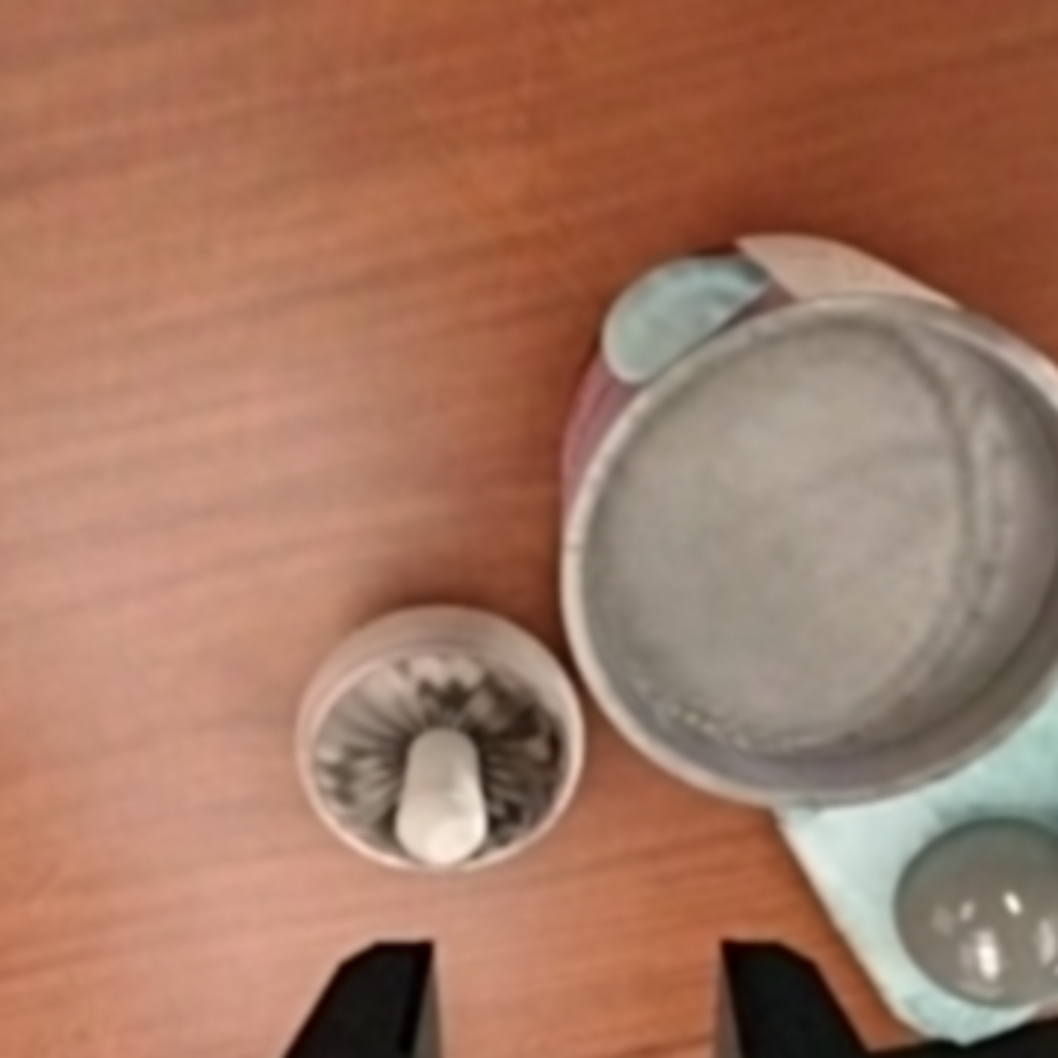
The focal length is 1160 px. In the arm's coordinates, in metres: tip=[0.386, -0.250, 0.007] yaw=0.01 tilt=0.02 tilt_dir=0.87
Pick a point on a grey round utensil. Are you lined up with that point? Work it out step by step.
Grey round utensil: at (988, 903)
Where the gripper would land: (572, 736)
Gap right in the picture ≈ 0.070 m
Gap up in the picture ≈ -0.017 m
Picture right, in the arm's axes = (cos(yaw), sin(yaw)) = (cos(0.01), sin(0.01)) = (1.000, 0.010)
Picture up, in the arm's axes = (-sin(yaw), cos(yaw)) = (-0.010, 1.000)
Move = gap right · picture right + gap up · picture up = 0.070 · (1.000, 0.010) + (-0.017) · (-0.010, 1.000) = (0.070, -0.016) m
Goal = tip + move = (0.386, -0.250) + (0.070, -0.016) = (0.456, -0.266) m
Length of the move = √(0.070² + (-0.016)²) = 0.072 m
Lined up (within 0.02 m)? 0.072 ≥ 0.02, so no
